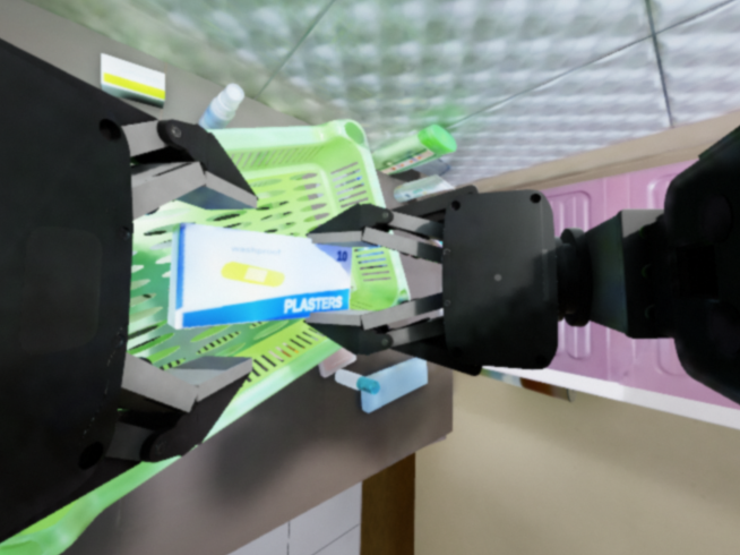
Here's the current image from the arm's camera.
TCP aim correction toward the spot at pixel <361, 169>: Right by 4 centimetres, up by 11 centimetres.
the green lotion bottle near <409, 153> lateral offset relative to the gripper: Right by 8 centimetres.
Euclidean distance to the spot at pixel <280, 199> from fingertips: 14 centimetres.
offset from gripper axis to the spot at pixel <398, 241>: Right by 8 centimetres, up by 2 centimetres.
